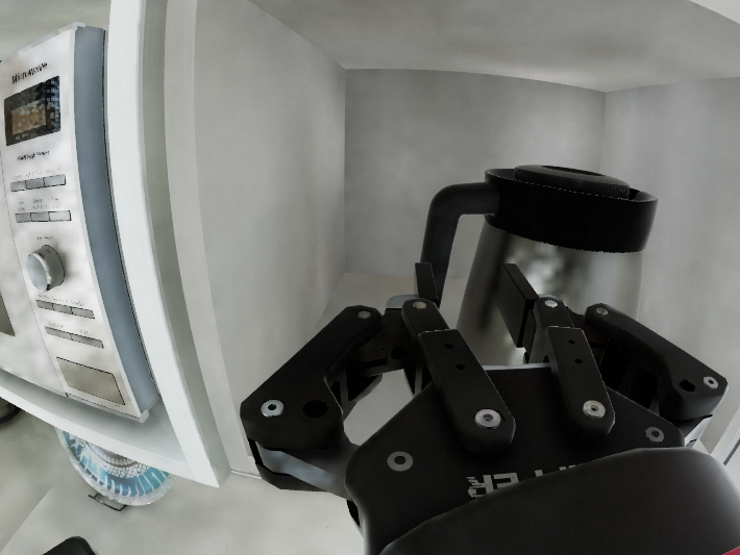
Is point x=543, y=244 further back in the scene than point x=284, y=179? True or false?
=> False
Point x=206, y=527 or point x=149, y=370: which one is nearer the camera?
=> point x=149, y=370
Point x=333, y=275 — depth in centimeters? Leave out the unit.
=> 47.4
Please report the distance between the lens and point x=5, y=336. Answer in centimeters. Leave out the unit.
=> 22.5
At what distance from the camera does point x=119, y=316 appear in centimeters? Leave out the unit.
=> 20.9
